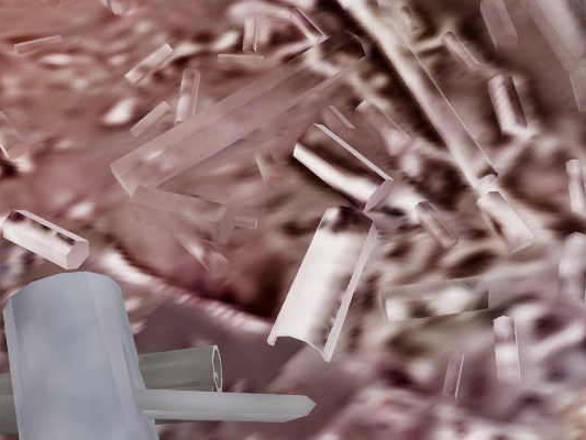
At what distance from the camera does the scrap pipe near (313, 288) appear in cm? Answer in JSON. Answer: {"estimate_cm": 22.0}
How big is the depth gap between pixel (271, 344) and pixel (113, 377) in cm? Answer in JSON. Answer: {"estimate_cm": 3.2}
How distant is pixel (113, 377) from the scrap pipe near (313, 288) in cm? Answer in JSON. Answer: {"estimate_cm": 7.4}
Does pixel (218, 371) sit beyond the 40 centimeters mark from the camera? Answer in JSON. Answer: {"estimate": false}
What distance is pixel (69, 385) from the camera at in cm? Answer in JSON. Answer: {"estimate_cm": 18.4}
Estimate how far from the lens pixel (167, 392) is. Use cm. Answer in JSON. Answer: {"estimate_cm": 19.6}
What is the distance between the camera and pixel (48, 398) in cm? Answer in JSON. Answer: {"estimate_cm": 18.2}
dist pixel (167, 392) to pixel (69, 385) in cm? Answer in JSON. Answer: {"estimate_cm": 3.0}
